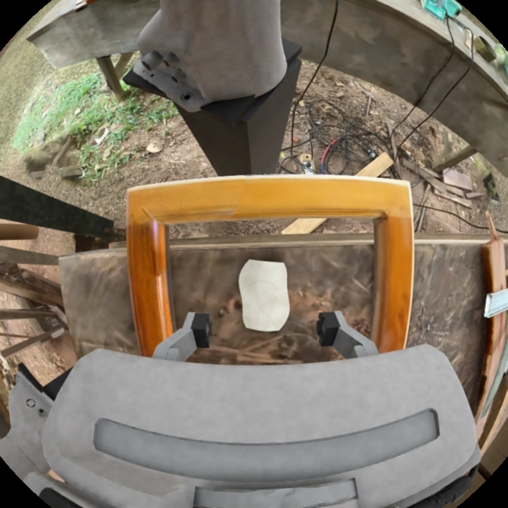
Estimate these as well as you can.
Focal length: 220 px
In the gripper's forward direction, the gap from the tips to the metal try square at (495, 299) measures 0.03 meters.
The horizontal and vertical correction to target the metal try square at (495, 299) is 0.37 meters to the right and 0.05 meters down.
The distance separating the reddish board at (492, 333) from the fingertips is 0.43 meters.
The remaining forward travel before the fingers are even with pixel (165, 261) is 0.09 meters.
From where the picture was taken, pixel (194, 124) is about 0.33 meters away.
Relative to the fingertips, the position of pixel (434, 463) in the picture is lower.
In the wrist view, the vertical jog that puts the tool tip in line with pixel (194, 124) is 0.15 meters up.
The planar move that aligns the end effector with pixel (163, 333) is 0.10 meters to the left and 0.07 meters down.
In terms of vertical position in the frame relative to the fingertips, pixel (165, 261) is further up.
